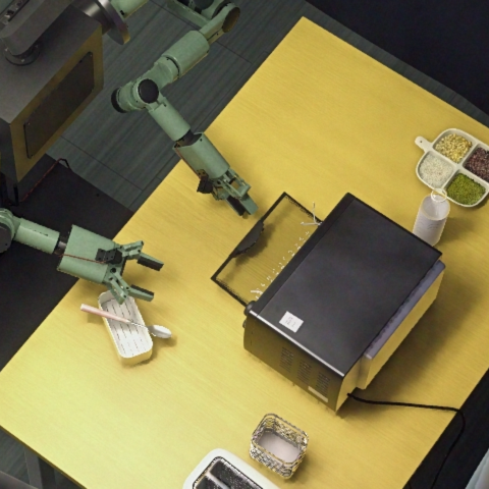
Tell me how far into the scene the silver wire utensil holder sits, measured from the camera.
A) 3.39 metres
B) 1.60 metres
Answer: A
I'm curious how wide the black toaster oven at (324, 297) is.
A) 0.87 metres
B) 0.18 metres
C) 0.40 metres
Answer: C
